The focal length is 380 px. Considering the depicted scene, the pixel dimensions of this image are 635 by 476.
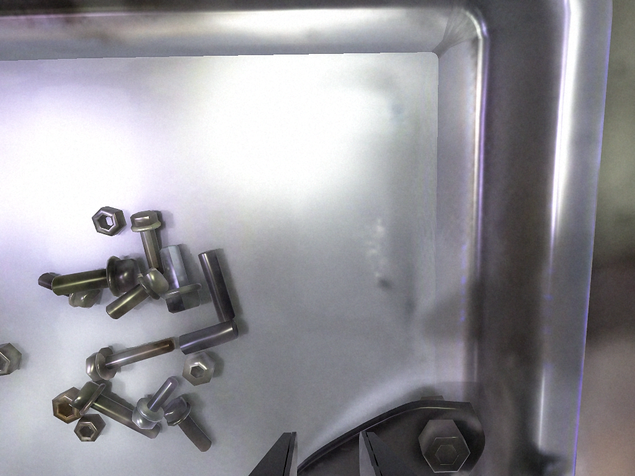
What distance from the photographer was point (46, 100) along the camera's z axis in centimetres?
9.8

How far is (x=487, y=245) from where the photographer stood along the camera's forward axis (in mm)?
104

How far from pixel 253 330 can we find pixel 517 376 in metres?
0.07

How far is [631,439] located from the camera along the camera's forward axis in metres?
0.12

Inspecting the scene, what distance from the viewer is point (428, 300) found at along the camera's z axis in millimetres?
108

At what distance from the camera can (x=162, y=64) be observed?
0.10 meters

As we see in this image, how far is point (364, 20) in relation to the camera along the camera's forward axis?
9.6 centimetres

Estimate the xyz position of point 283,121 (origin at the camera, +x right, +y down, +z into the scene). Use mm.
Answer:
(-9, -31, 100)

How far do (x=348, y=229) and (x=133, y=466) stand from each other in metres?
0.10

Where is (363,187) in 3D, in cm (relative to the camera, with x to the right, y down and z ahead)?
(1.2, -1.4, 10.3)

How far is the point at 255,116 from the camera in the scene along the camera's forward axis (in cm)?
9.9

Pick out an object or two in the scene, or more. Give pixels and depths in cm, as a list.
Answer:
- tiny screw (155, 284): 9.7 cm
- stubby flange bolt (178, 299): 9.8 cm
- tiny nut (98, 427): 11.1 cm
- tiny pin (221, 294): 10.3 cm

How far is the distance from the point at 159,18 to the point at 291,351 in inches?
3.73

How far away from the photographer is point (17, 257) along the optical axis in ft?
0.35

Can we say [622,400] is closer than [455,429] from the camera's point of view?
No

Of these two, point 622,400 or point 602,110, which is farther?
point 622,400

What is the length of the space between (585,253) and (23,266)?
146 millimetres
